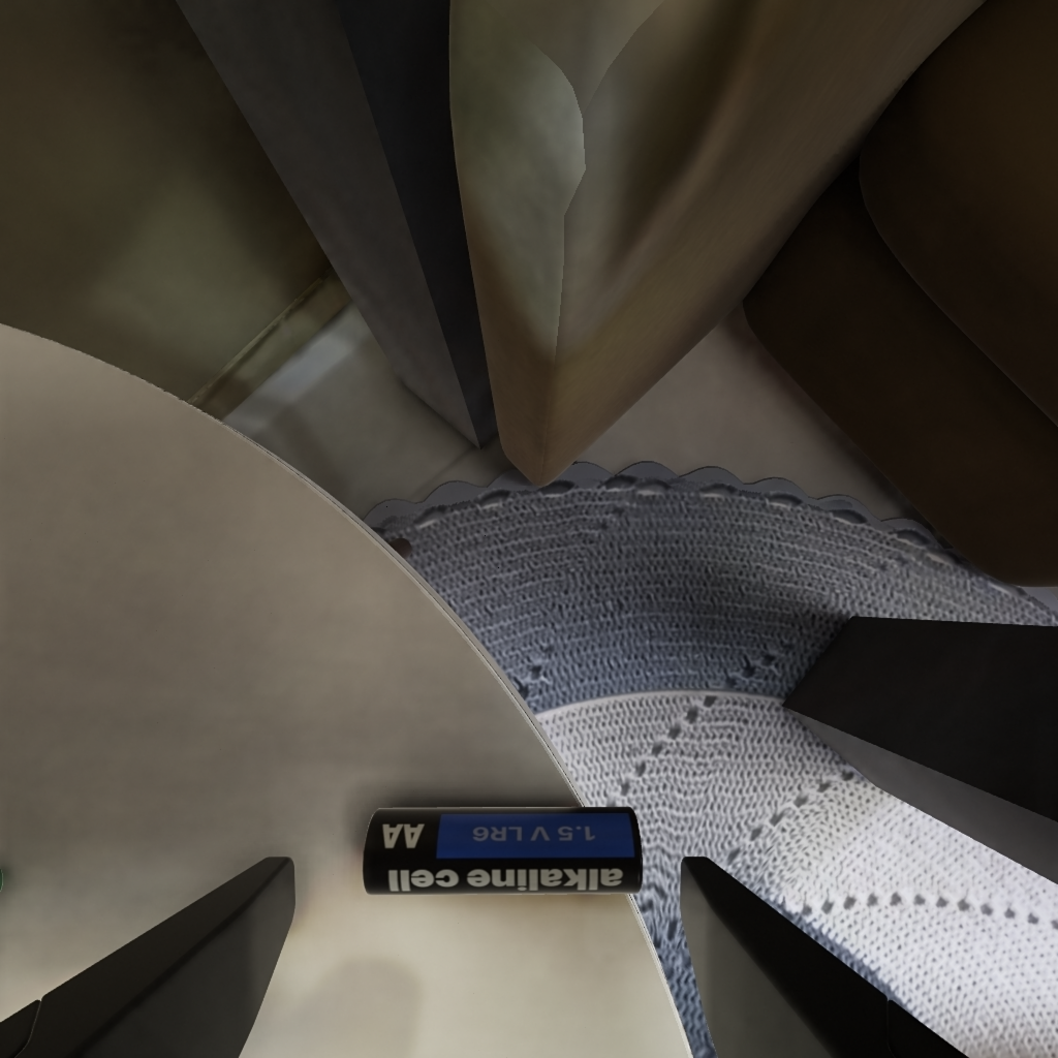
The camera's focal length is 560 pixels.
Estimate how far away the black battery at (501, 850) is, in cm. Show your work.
Real size ≈ 4.9 cm
Edges: (362, 850), (641, 850)
Size in pixels = 641 - 362 = 279 px
Depth = focal length × real size / size in pixels = 560 × 4.9 / 279 = 9.8 cm
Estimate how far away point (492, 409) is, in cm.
63.5
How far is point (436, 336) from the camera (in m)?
0.42
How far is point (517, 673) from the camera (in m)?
0.68
